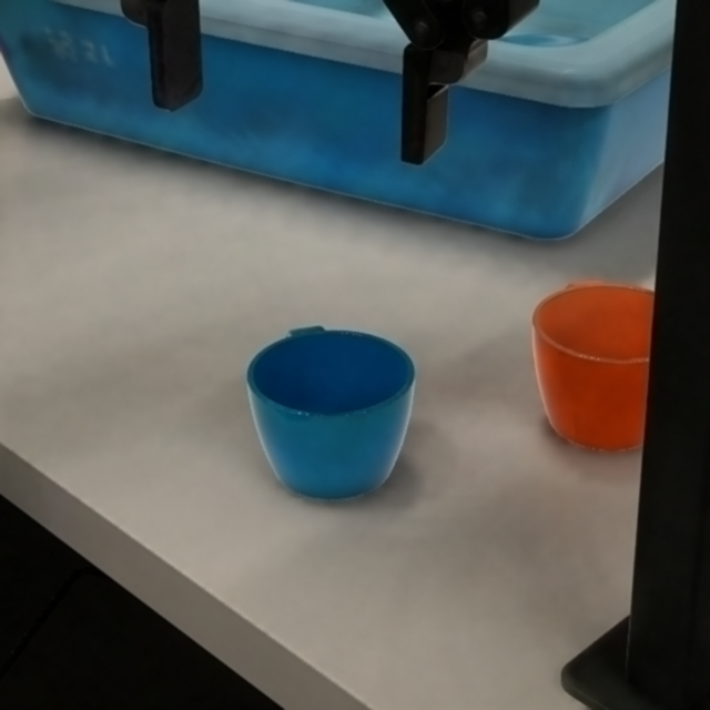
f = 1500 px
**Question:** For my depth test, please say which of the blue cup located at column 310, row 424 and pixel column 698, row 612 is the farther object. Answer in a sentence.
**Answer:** For the blue cup located at column 310, row 424 versus pixel column 698, row 612, the deeper object is the blue cup located at column 310, row 424.

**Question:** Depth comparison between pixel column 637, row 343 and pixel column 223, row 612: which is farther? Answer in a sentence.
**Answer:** Between pixel column 223, row 612 and pixel column 637, row 343, the one that lies farther from the camera is pixel column 637, row 343.

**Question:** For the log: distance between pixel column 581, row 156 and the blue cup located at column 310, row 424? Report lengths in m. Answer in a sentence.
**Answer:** The estimated distance from the blue cup located at column 310, row 424 to pixel column 581, row 156 is 0.227 metres.

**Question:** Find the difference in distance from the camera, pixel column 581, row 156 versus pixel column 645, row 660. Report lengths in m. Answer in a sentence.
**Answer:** Measured from the camera, pixel column 581, row 156 sits behind pixel column 645, row 660 by 0.232 metres.

